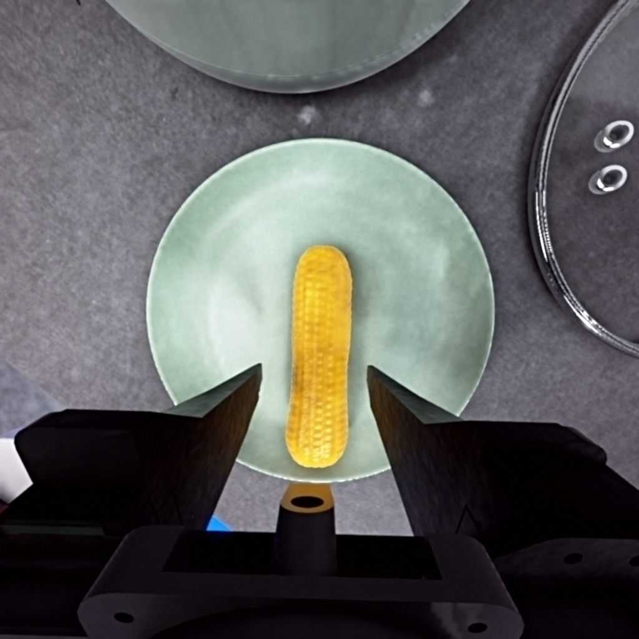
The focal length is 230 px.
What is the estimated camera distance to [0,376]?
3.295ft

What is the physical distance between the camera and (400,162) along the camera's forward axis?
0.120 meters

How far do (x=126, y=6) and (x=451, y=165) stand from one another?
6.75 inches

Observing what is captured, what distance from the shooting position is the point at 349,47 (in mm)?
97

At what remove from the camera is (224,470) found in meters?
0.092

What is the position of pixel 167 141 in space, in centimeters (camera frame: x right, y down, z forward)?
(-9.5, -11.2, 14.6)

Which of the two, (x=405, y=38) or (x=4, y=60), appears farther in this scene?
(x=4, y=60)

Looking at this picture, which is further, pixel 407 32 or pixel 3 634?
pixel 407 32

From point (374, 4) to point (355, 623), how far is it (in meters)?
0.161

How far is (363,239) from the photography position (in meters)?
0.147

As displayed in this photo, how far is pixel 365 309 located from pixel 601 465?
4.47 inches

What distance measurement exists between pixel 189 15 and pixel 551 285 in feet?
0.722

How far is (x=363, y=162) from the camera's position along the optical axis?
12.7 centimetres

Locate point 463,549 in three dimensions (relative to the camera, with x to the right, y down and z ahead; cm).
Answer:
(2.0, 3.2, 3.3)

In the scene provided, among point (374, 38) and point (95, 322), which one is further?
point (95, 322)

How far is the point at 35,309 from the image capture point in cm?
16.5

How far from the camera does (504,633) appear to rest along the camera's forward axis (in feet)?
0.098

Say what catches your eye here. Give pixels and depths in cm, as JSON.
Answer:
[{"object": "yellow corn", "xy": [322, 301], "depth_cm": 12.2}]
